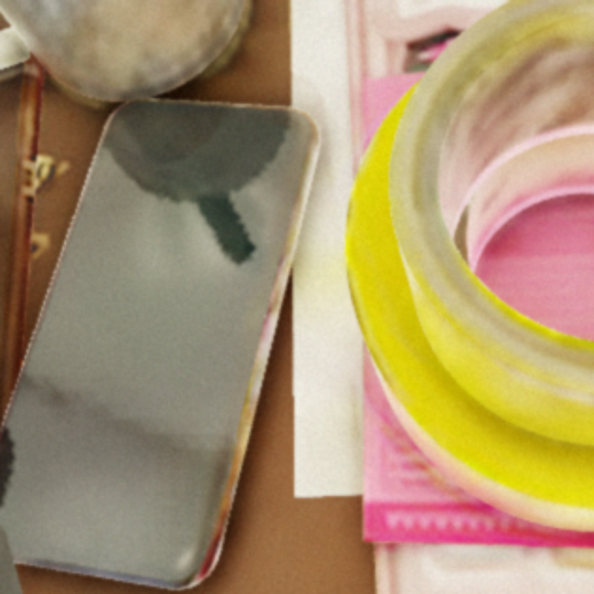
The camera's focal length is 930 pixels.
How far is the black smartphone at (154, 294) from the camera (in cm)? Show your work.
True size ≈ 15.6 cm
Endpoints: (85, 574), (203, 101)
Apparent size = √((203 - 85)² + (574 - 101)²) = 487 px
Depth = focal length × true size / apparent size = 930 × 15.6 / 487 = 29.8 cm
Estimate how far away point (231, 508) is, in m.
0.276
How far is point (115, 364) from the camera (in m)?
0.289
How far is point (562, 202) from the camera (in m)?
0.288
